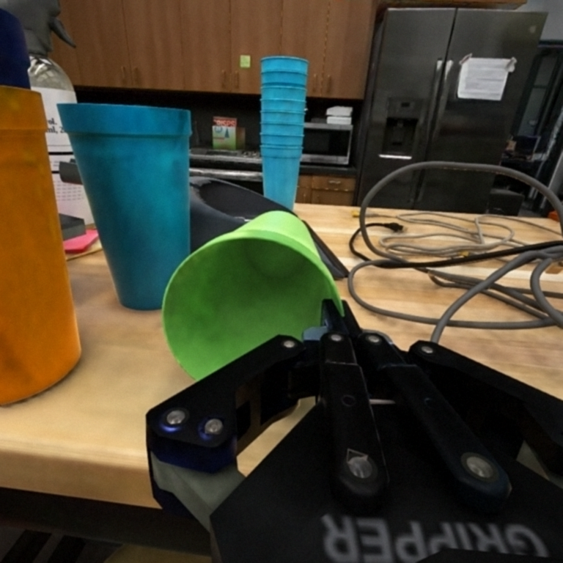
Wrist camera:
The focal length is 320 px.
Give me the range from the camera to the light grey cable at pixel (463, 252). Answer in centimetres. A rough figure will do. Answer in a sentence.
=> The estimated depth of the light grey cable at pixel (463, 252) from the camera is 39 cm.
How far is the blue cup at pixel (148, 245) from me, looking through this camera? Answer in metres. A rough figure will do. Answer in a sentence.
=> The blue cup at pixel (148, 245) has a depth from the camera of 0.24 m.
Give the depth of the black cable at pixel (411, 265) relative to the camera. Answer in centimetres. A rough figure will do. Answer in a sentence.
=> In camera coordinates, the black cable at pixel (411, 265) has a depth of 30 cm.
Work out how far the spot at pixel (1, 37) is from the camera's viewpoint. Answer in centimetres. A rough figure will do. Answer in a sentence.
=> The spot at pixel (1, 37) appears at a camera distance of 13 cm.
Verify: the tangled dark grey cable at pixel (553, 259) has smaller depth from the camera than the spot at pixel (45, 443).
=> no
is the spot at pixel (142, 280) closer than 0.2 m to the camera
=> no
